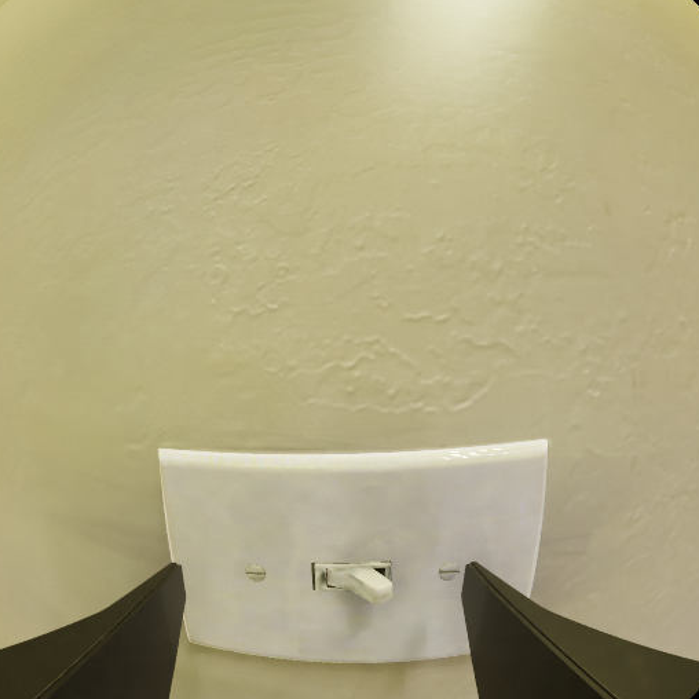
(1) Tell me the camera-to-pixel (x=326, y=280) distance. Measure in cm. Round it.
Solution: about 10 cm
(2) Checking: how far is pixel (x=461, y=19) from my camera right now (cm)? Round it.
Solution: about 12 cm
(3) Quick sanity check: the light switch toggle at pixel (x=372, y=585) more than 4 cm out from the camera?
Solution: yes
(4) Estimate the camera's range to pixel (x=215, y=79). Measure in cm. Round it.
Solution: about 12 cm
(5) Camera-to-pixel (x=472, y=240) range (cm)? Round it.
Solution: about 10 cm
